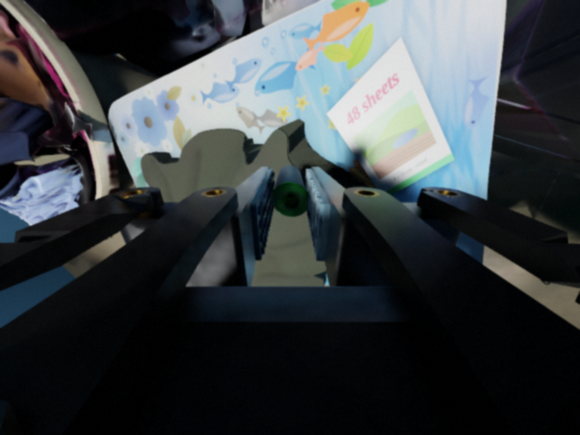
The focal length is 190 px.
Need the vertical delta between the gripper's pointing axis and the thin pocket notebook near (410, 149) in tool coordinates. (in centimetres)
up by 0.9 cm

Measured only along the gripper's pointing direction, how far away from the fingertips is the thin pocket notebook, in centimetres?
14.0 cm

Is the thin pocket notebook right of the gripper or left of it?
right

